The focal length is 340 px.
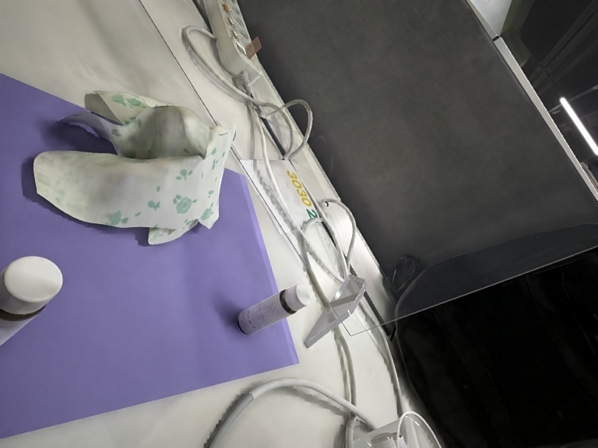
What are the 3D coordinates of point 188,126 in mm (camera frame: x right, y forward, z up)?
(-85, 262, 75)

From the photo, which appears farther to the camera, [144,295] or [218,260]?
[218,260]

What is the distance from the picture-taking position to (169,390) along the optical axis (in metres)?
0.245

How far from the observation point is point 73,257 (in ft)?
0.781

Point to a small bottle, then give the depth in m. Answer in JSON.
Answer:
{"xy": [245, 320], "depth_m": 0.325}

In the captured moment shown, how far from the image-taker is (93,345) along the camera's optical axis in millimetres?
221

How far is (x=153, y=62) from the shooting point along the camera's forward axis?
0.443 m

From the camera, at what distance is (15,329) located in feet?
0.503

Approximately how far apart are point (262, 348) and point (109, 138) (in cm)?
24.6

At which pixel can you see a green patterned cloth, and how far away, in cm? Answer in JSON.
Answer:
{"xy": [177, 196], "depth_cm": 27.6}

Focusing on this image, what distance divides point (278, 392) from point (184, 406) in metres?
0.108

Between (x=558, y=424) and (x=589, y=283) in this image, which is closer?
(x=589, y=283)

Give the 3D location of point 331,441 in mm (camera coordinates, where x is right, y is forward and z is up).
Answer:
(34, 358, -229)

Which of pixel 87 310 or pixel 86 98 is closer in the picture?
pixel 87 310

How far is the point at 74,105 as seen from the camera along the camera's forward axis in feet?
0.997

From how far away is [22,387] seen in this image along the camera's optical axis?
183mm

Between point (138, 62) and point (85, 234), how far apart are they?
0.268 meters

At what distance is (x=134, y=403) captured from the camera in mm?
223

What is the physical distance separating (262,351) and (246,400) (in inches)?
2.32
